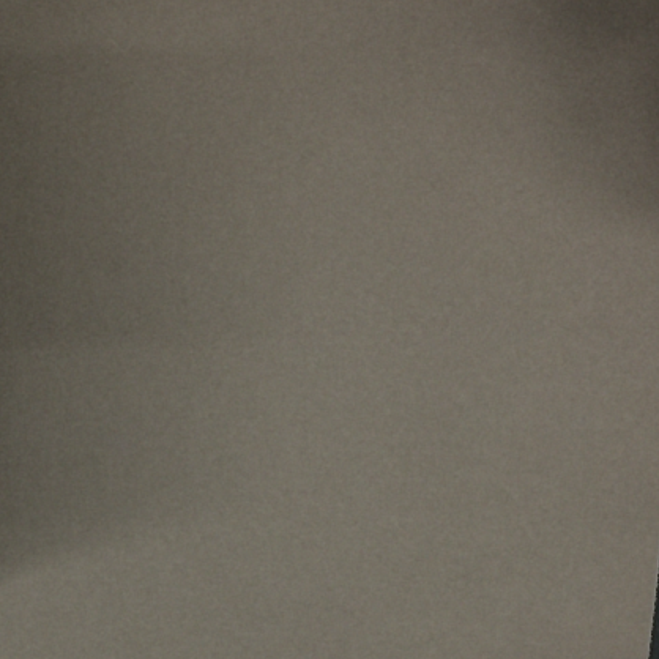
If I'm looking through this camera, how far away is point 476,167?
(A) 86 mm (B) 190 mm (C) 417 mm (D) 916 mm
C

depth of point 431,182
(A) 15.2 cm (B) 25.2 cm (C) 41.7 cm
C

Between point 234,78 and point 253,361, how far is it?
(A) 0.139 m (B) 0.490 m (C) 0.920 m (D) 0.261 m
A

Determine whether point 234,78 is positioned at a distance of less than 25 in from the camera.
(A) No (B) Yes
B

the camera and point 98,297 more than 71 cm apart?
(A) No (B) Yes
A

